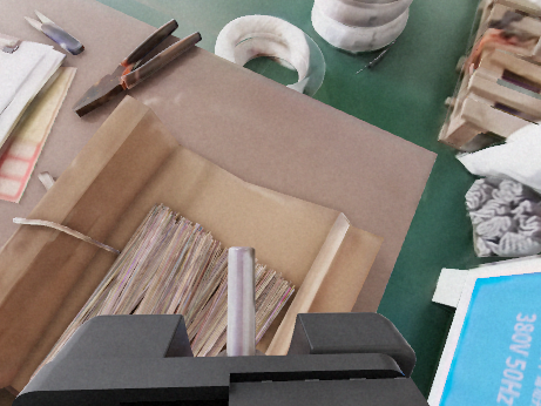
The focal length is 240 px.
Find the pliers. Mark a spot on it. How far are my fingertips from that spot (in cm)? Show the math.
Where the fingertips would meet: pixel (239, 355), depth ≈ 15.0 cm
Pliers: pixel (108, 87), depth ≈ 30.7 cm
Ahead = object depth - fingertip depth = 30.7 - 15.0 = 15.7 cm
Right of the fingertips ≈ -17.6 cm
Down from the fingertips ≈ -26.0 cm
Straight-line distance = sqrt(ahead^2 + right^2 + down^2) = sqrt(15.7^2 + (-17.6)^2 + (-26.0)^2) = 35.1 cm
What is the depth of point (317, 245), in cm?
26.5
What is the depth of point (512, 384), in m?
0.559
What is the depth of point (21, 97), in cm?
29.8
